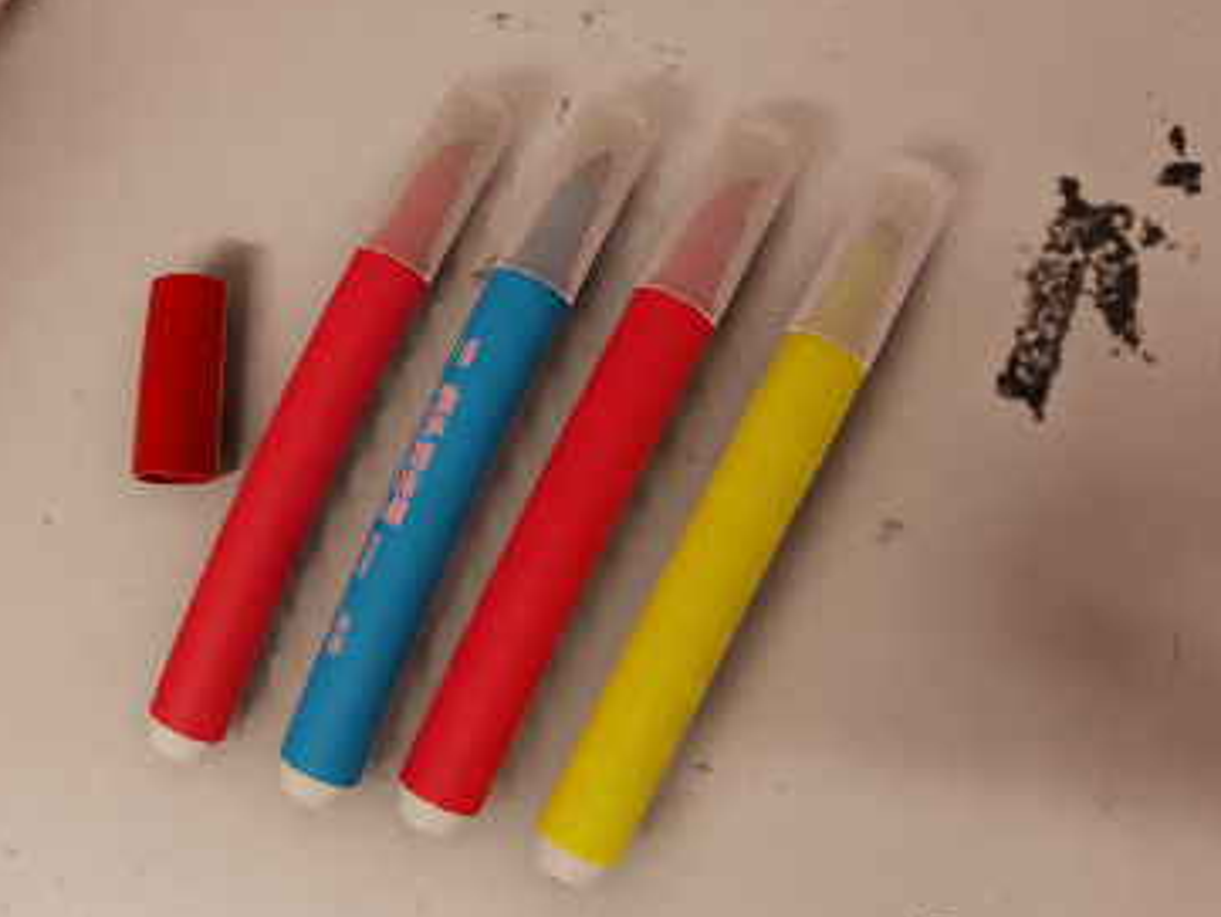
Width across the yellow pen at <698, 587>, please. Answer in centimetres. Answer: 1.4 centimetres.
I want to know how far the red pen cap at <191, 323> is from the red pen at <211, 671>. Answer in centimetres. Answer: 6.4 centimetres.
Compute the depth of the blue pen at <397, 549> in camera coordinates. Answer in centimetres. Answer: 16.3 centimetres.
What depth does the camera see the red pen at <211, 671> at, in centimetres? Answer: 16.5 centimetres.
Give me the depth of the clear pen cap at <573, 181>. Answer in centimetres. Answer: 16.4 centimetres.
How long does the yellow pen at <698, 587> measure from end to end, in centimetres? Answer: 9.7 centimetres.
